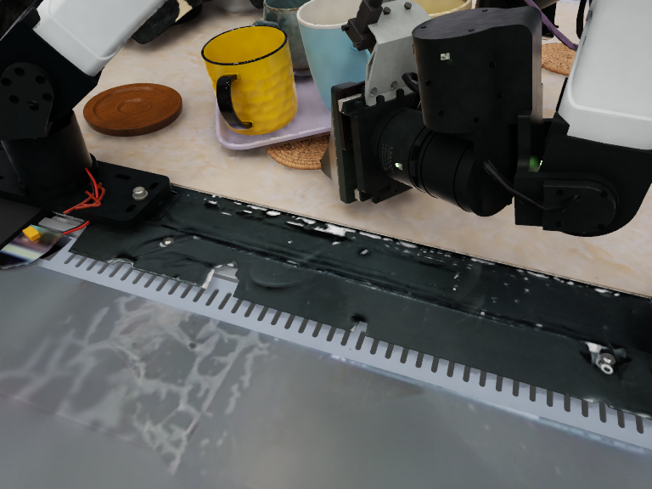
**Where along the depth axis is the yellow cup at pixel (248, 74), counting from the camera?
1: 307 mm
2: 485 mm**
2

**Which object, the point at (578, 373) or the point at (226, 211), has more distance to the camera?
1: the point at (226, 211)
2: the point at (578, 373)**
1

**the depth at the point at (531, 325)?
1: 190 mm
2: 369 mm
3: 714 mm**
2

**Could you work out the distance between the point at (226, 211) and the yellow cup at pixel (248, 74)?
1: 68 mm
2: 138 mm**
2

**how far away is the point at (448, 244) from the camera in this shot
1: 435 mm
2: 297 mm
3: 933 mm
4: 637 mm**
1

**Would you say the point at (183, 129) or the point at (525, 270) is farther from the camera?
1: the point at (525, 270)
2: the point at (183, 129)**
2

